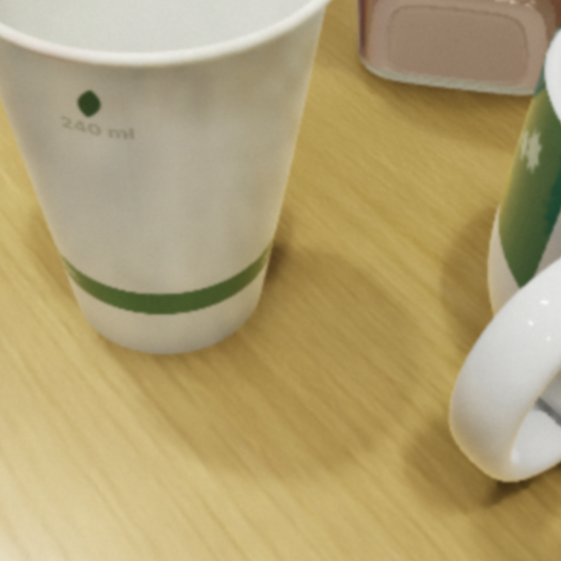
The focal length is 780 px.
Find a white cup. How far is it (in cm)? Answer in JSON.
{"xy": [159, 85], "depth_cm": 15.4}
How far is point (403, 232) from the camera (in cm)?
27.3
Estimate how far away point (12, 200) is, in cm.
28.5
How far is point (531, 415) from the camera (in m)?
0.202
